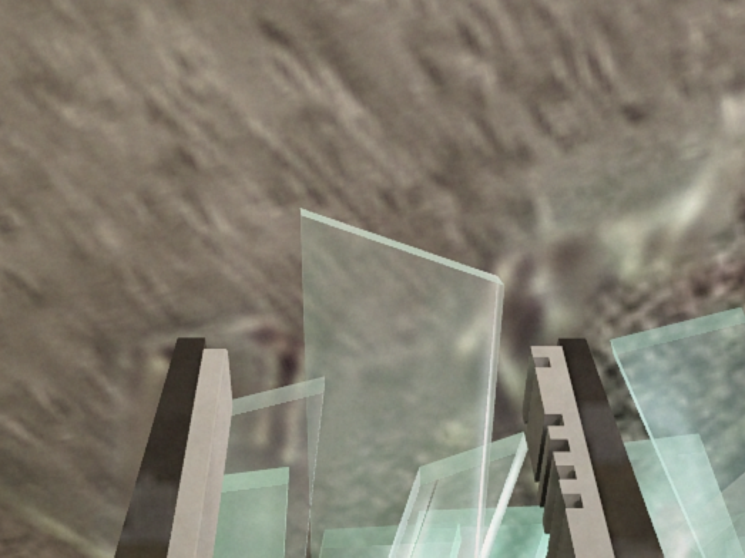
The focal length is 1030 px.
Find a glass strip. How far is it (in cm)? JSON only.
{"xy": [392, 390], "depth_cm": 15.0}
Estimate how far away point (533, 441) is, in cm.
13.0
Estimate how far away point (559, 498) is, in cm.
11.4
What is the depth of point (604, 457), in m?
0.117
